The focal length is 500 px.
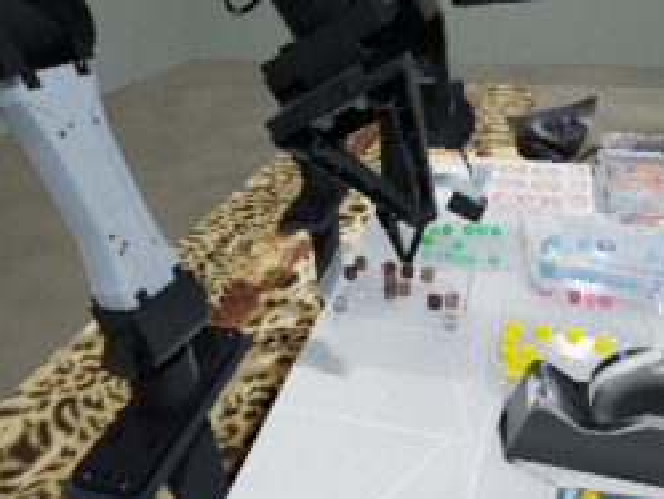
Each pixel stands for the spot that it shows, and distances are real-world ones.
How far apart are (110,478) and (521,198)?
0.70 meters

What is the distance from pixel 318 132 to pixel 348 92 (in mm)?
25

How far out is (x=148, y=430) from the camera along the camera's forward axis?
515mm

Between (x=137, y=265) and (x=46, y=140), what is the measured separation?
11.7cm

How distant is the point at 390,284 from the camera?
0.60 metres

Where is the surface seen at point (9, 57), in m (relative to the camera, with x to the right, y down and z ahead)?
(-0.214, -0.132, 0.346)

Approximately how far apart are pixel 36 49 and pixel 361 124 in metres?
0.29

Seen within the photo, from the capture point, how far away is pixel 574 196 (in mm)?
846

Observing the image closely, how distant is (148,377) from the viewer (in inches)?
19.48

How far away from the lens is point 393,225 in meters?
0.62

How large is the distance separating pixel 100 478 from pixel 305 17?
1.436 ft

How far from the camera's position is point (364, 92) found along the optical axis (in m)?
0.19

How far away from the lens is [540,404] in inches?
16.75

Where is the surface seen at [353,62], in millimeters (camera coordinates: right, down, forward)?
(10, -80, 203)

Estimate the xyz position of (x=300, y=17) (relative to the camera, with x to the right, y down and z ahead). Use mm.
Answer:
(-14, -109, 223)

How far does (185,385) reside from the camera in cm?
52.2

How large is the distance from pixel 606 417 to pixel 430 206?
0.32 m

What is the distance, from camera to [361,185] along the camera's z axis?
0.23 m
